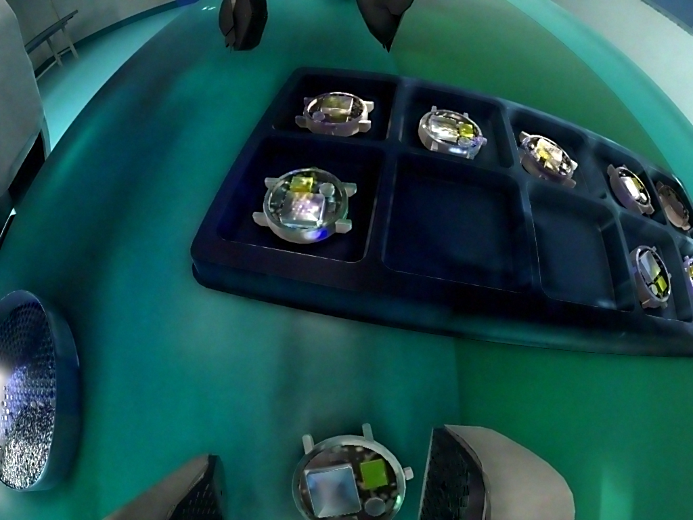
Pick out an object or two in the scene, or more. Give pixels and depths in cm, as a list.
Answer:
- round shallow dish (52, 371): 9.2 cm
- watch case (626, 187): 14.0 cm

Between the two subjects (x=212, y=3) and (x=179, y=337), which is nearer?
(x=179, y=337)

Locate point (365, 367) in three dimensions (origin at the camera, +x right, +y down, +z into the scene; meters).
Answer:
(0.007, 0.039, 0.107)

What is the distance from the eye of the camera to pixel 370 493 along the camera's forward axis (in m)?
0.080

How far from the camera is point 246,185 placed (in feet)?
0.440

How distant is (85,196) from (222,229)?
0.431 feet

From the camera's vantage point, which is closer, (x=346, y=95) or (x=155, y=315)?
(x=155, y=315)

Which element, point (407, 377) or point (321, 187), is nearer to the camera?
point (407, 377)

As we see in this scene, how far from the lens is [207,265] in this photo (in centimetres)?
11.1

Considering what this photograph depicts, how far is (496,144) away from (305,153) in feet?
0.371

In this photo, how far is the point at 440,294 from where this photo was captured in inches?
4.09

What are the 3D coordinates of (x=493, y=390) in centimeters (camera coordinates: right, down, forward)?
(5.7, 5.0, 10.2)

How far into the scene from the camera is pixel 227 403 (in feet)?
0.327

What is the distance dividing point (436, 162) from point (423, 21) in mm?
277

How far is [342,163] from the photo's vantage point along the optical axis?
0.150 metres

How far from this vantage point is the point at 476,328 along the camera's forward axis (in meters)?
0.108

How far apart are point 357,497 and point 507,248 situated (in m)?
0.119

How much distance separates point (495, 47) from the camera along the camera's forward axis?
25.0cm
